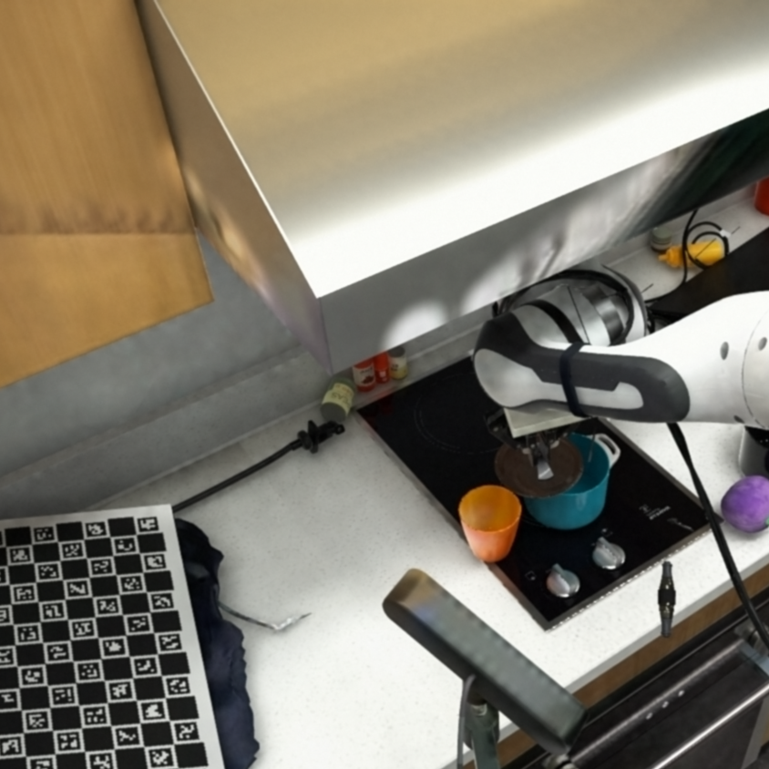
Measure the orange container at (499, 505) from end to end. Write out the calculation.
Physical size ≈ 9.9 cm
Edges: (483, 485), (502, 559)
Size in pixels = sqrt((502 - 483)^2 + (559 - 485)^2) = 76 px
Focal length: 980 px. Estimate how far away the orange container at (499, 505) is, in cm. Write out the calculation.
Distance = focal length * physical size / size in pixels = 980 * 9.9 / 76 = 127.7 cm
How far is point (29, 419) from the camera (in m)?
1.275
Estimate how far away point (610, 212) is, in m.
0.779
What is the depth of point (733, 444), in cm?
142.1
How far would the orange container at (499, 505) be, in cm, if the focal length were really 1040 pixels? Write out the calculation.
Distance = focal length * physical size / size in pixels = 1040 * 9.9 / 76 = 135.5 cm
